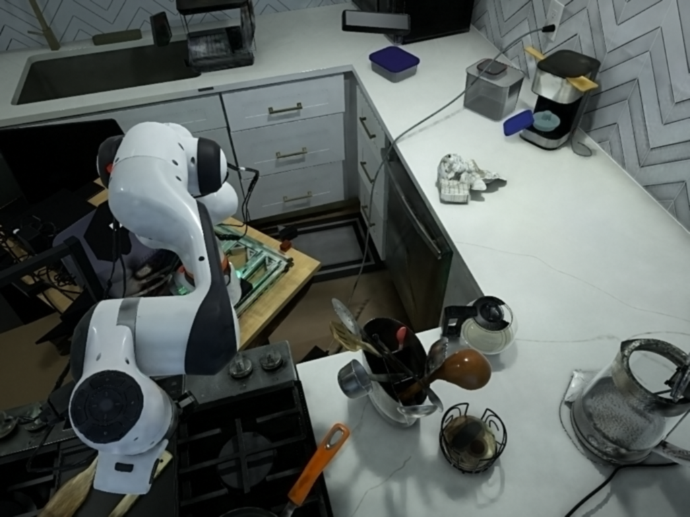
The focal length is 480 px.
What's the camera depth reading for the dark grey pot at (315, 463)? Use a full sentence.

The dark grey pot at (315, 463) sits 0.79 meters from the camera.

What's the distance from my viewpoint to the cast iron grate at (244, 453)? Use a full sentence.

The range from the camera to the cast iron grate at (244, 453) is 0.95 meters.

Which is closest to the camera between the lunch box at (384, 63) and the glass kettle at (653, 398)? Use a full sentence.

Between the lunch box at (384, 63) and the glass kettle at (653, 398), the lens is nearest to the glass kettle.

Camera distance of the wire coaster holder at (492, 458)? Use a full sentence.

The z-distance from the camera to the wire coaster holder at (492, 458) is 0.88 meters.

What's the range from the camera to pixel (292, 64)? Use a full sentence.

Pixel (292, 64) sits 2.07 meters from the camera.

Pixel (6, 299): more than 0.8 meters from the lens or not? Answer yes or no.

yes

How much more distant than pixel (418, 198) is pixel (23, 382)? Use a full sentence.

The depth gap between pixel (418, 198) and the farther pixel (23, 382) is 0.48 meters.

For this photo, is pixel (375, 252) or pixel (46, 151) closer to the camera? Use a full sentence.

Between pixel (375, 252) and pixel (46, 151), the one more in the foreground is pixel (46, 151).

